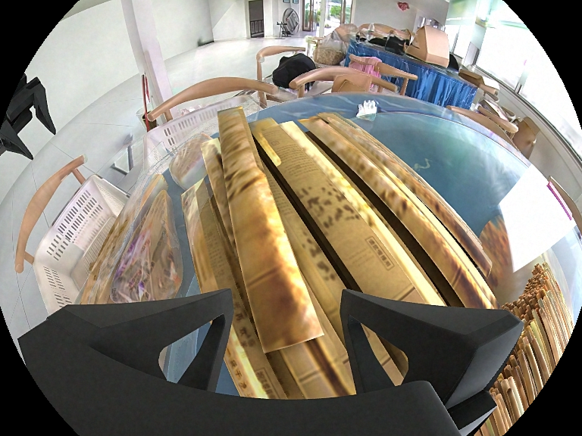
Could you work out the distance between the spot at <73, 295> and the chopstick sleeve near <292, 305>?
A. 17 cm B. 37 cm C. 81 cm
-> C.
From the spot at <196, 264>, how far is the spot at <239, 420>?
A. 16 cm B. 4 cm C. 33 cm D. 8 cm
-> A.
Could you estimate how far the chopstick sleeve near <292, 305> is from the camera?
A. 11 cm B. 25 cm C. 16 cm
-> A.
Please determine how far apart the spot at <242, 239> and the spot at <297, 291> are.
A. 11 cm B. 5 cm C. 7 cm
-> B.
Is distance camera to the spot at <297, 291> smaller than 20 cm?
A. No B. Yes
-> B.
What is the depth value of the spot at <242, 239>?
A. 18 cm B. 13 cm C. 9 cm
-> B.
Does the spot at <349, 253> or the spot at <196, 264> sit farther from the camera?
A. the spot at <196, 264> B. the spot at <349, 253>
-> A.
